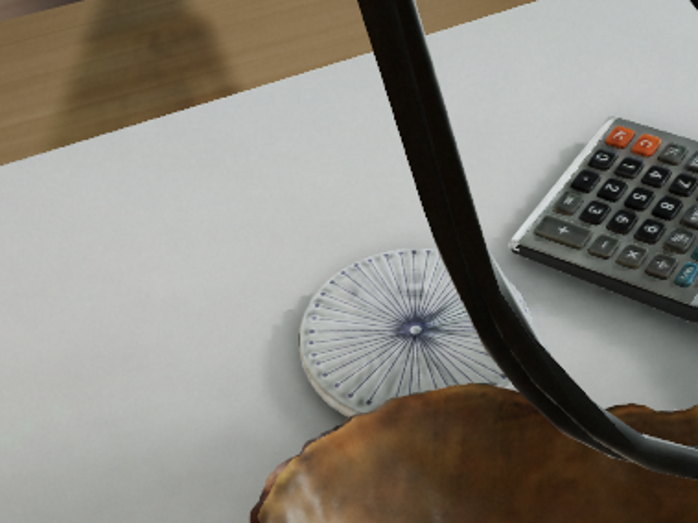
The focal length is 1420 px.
Q1. How far off is the point at (682, 490) from whoever took this picture (centimeters)? Leave out the unit.
A1. 52.9

Q2. Find the distance between the point at (291, 488) and the camera. (in centimeters) Leave out the unit.
A2. 52.5

Q3. Depth of the point at (65, 91) from the viewer (centimeters)? Leave out the unit.
A3. 199.4

Q4. Please give distance of the point at (385, 418) from the point at (387, 244). (in centimeters) Leave out the unit.
A4. 14.7

Q5. Report the point-to-point distance between the point at (185, 488) and the point at (118, 133). (in centimeters) Leave out the unit.
A5. 23.8

Q6. Relative to the camera, is the point at (118, 133) nearer than the point at (385, 418)? (yes/no)
A6. No.

Q7. camera distance: the point at (185, 488) less than the point at (387, 244)? (yes/no)
A7. Yes.

